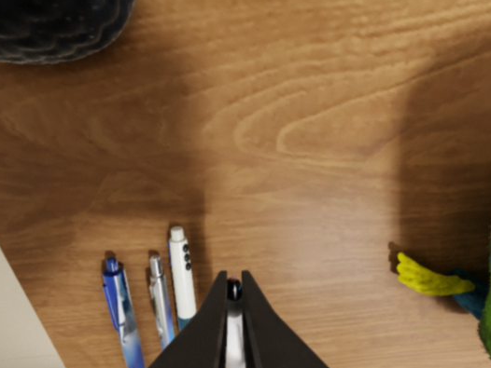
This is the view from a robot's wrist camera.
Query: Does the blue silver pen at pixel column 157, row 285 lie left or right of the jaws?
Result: left
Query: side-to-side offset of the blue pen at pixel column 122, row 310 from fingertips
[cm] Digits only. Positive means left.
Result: +6.8
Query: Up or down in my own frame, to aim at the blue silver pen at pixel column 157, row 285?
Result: down
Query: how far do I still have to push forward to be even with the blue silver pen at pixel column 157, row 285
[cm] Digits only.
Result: 2.6
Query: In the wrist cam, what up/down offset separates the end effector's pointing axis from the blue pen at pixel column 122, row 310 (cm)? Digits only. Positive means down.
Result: +4.8
